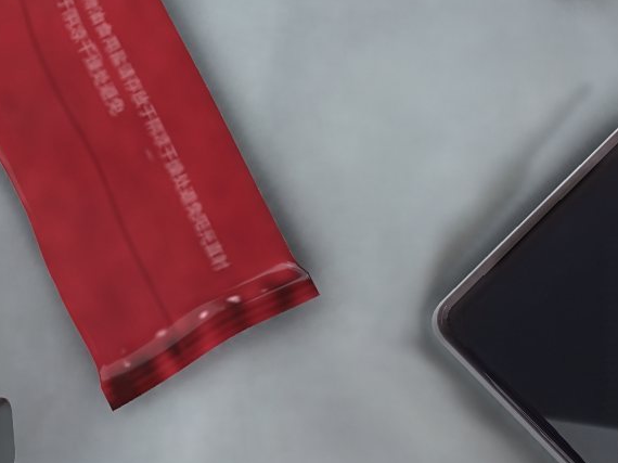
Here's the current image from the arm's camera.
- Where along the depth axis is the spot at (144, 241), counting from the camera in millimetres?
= 175
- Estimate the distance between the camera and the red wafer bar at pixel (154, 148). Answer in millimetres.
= 179
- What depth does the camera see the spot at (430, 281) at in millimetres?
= 181
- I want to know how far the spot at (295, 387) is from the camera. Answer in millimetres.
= 176
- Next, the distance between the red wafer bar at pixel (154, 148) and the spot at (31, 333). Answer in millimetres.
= 51
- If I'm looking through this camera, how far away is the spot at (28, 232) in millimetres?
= 183
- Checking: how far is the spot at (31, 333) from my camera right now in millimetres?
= 178
